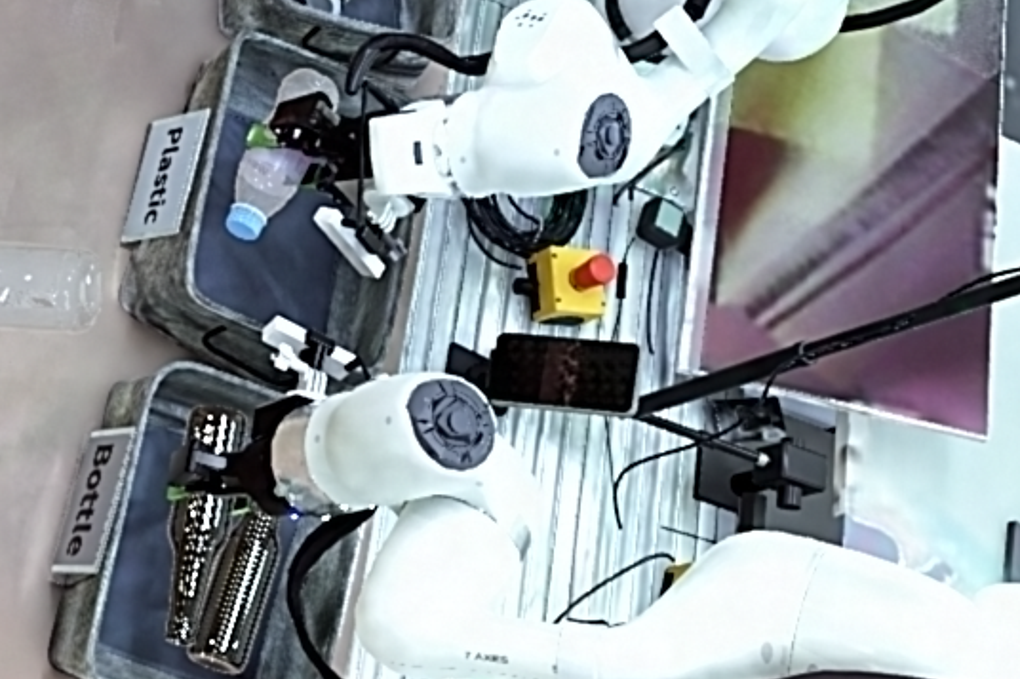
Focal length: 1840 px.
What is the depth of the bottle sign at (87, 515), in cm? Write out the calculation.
Physical span ~ 12.4 cm
Edge pixels: (73, 572), (111, 427)
Span in the image = sqrt((111 - 73)**2 + (572 - 427)**2) = 150 px
Distance from the camera = focal length * physical span / span in the image = 1840 * 12.4 / 150 = 152.1 cm
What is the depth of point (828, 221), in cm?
213.3
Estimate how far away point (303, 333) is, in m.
1.503
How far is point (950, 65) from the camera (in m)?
2.250
